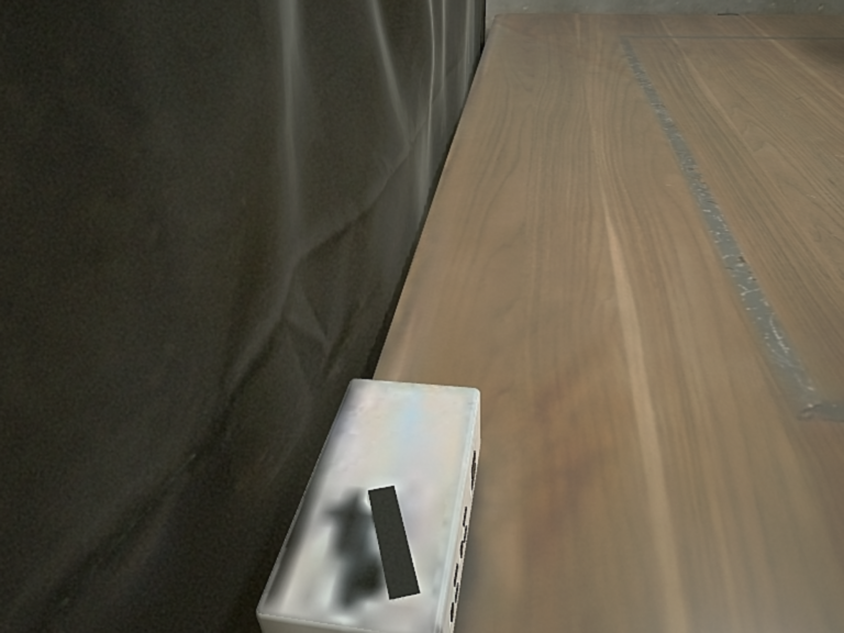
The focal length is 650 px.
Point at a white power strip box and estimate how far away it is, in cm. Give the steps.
Location: (413, 445)
Edge pixels: (301, 500), (467, 524)
Size in pixels = √((467 − 301)² + (524 − 500)²) = 168 px
Actual size ≈ 7.6 cm
Depth = focal length × actual size / size in pixels = 650 × 7.6 / 168 = 29.4 cm
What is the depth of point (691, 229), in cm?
59.0
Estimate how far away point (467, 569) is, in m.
0.311
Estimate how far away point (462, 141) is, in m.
0.790
